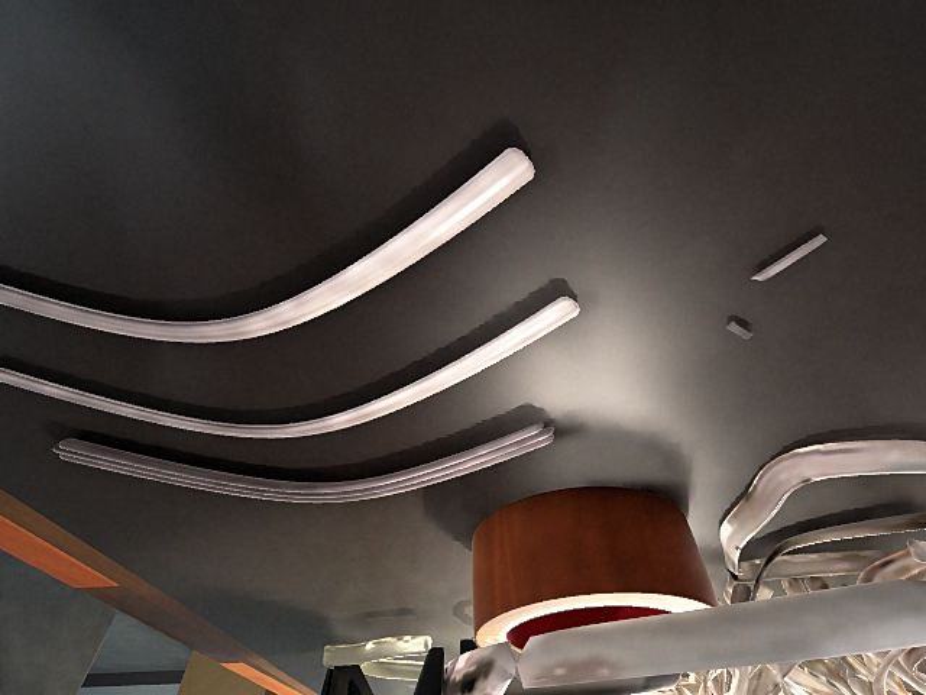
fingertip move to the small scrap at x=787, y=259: 83 millimeters right; 83 millimeters up; 44 millimeters forward.
